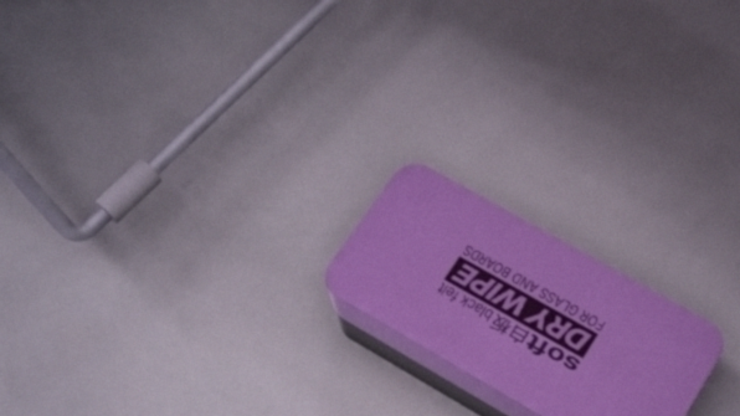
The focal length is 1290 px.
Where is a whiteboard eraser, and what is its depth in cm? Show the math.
Pixel: (456, 311)
Edges: (467, 408), (565, 242)
Size in pixels = √((565 - 467)² + (408 - 242)²) = 193 px
Actual size ≈ 5.6 cm
Distance = focal length × actual size / size in pixels = 1290 × 5.6 / 193 = 37.4 cm
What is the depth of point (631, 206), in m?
0.406
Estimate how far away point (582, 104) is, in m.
0.420
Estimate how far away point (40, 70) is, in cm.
42.8
